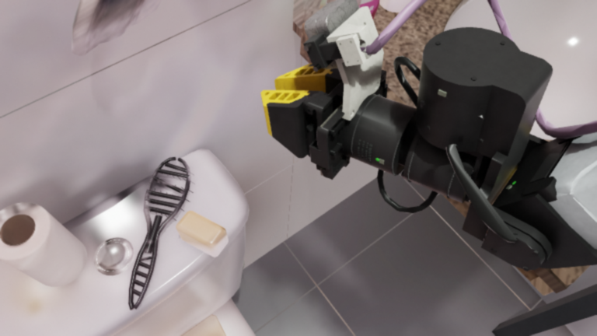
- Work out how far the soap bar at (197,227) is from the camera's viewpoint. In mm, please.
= 562
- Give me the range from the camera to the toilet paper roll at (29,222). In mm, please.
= 511
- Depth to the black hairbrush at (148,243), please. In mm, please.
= 583
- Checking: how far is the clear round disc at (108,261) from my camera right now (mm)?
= 581
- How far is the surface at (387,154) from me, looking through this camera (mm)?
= 338
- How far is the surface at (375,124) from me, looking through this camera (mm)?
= 340
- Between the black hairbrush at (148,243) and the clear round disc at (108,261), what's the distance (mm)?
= 59
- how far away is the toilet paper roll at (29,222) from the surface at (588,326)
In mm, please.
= 1371
